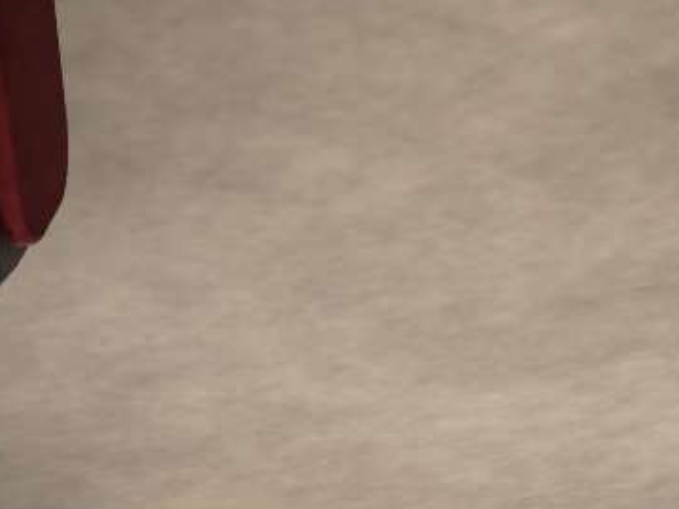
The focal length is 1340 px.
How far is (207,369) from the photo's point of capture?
60.6 cm

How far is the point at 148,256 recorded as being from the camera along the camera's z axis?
51.0 cm

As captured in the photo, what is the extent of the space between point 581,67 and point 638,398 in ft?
1.063

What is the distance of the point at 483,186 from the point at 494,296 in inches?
3.76

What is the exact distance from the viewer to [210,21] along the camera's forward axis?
39.4cm

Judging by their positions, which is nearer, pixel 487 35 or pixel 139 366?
pixel 487 35

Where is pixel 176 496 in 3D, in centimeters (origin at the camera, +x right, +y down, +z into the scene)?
(-8.9, 13.3, 74.6)

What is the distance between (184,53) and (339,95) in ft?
0.183

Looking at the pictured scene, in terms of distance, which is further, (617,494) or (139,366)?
(617,494)

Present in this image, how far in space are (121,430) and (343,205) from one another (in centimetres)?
21.4

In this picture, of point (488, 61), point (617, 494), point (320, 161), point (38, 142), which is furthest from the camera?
point (617, 494)

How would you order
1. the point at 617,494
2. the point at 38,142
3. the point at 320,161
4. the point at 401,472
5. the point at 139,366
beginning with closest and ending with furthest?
the point at 38,142
the point at 320,161
the point at 139,366
the point at 401,472
the point at 617,494

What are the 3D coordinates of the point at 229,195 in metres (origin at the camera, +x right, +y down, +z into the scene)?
(-0.039, -0.021, 0.480)

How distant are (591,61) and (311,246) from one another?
13.9cm

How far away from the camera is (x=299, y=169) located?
47.1 cm

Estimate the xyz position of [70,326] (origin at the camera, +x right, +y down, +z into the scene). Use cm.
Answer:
(-10.8, 2.9, 55.0)

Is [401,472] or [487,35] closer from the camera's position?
[487,35]

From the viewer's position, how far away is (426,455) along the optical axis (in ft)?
2.455

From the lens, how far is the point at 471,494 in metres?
0.824

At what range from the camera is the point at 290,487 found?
0.761m

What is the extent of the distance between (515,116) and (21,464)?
337 mm

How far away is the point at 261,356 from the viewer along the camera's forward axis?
0.603 m

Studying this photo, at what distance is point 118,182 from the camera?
1.517 ft
